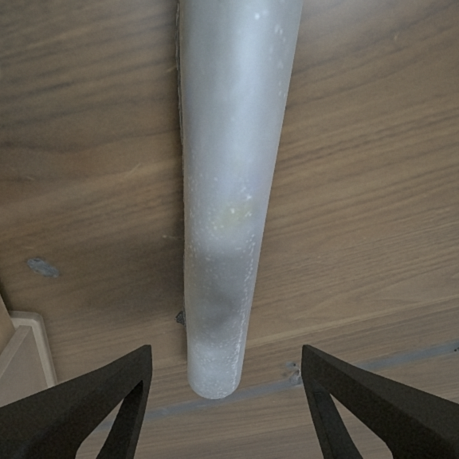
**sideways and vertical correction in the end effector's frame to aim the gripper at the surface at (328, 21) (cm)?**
The gripper should go 4.8cm right and 14.7cm up.

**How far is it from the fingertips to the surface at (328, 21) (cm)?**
The fingertips are 16.1cm from the surface at (328, 21).

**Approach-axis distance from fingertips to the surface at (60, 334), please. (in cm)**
About 10.9cm along the axis.

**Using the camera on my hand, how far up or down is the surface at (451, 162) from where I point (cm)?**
Offset is 8.3cm up.

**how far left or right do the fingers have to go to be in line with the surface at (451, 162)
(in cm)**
Roughly 14.0cm right for the surface at (451, 162).

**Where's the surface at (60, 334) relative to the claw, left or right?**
My answer: left.

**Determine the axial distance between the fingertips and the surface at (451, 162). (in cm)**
That'd be 7.3cm.

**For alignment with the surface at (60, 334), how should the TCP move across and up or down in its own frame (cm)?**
You'd move 13.5cm left and 5.5cm down.

